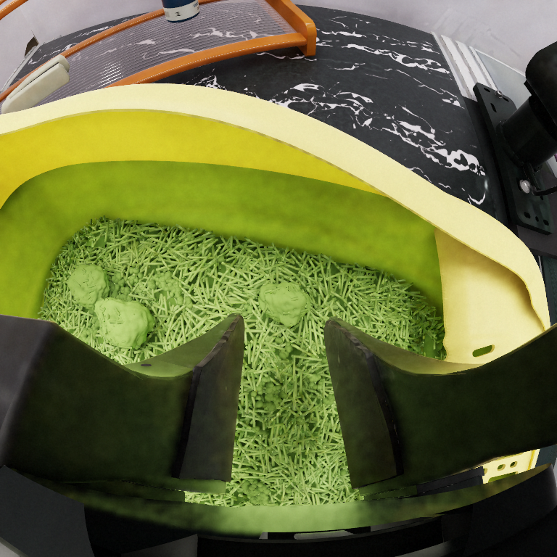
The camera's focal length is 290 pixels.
Distance from camera: which is greater, the spot at pixel (479, 481) or the spot at pixel (364, 268)?
=> The spot at pixel (364, 268).
Which is the closer of the two, the stapler at (32, 91) or the spot at pixel (101, 230)?
=> The spot at pixel (101, 230).
Find the depth of the spot at pixel (499, 77).
=> 278 millimeters.
What's the depth of the spot at pixel (12, 120) in this frame?
=> 60 millimeters.
From the stapler at (32, 91), how far is the spot at pixel (364, 268)?
=> 404 millimeters.
